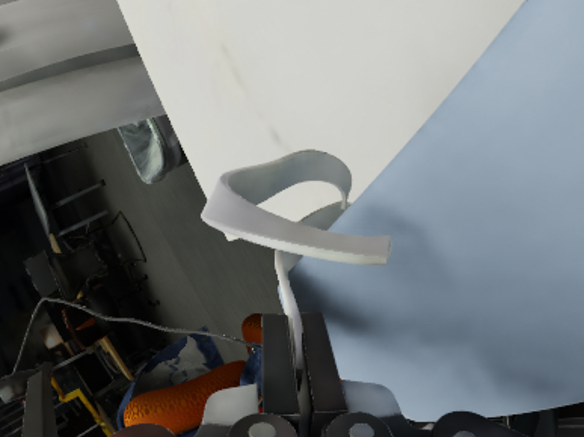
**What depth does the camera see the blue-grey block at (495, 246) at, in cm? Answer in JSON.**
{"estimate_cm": 5.8}

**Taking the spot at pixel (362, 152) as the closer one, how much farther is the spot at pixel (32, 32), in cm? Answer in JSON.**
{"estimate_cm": 20.2}

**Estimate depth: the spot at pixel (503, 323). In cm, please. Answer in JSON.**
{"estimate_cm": 6.5}

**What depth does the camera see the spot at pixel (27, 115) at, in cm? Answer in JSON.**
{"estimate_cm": 55.9}

